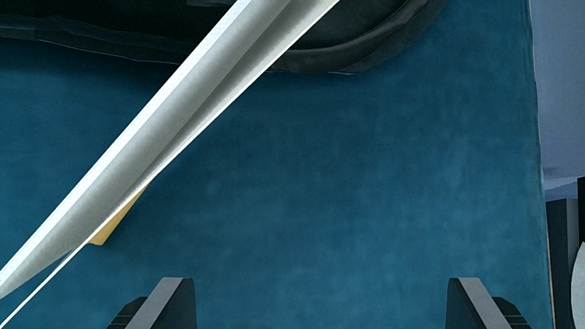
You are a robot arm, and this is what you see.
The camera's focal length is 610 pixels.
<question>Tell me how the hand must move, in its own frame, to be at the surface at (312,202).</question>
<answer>Using the gripper's own axes, the move from the fingertips to the surface at (312,202) is 0.9 centimetres left, 2.9 centimetres down and 22.6 centimetres forward.</answer>
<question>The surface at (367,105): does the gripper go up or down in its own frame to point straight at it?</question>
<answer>In gripper coordinates, the vertical direction toward the surface at (367,105) is up.</answer>
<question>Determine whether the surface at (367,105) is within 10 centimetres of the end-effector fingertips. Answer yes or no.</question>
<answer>no</answer>
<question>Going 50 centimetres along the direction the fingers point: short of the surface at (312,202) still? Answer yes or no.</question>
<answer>no</answer>
